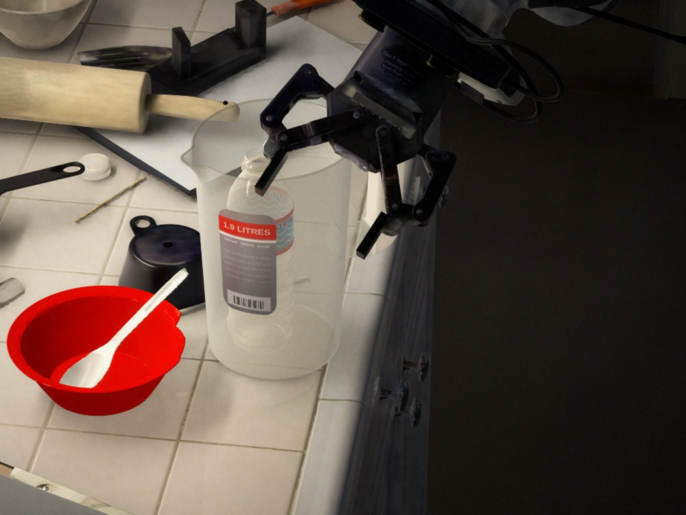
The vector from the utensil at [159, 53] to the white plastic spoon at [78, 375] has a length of 0.55 m.
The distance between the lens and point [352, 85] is 2.03 m.
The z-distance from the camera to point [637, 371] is 3.76 m.
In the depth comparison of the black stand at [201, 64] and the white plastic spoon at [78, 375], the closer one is the white plastic spoon.
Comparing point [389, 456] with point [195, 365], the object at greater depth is point [389, 456].
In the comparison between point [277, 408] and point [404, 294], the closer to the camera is point [277, 408].
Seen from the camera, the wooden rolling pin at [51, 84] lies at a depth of 2.49 m.
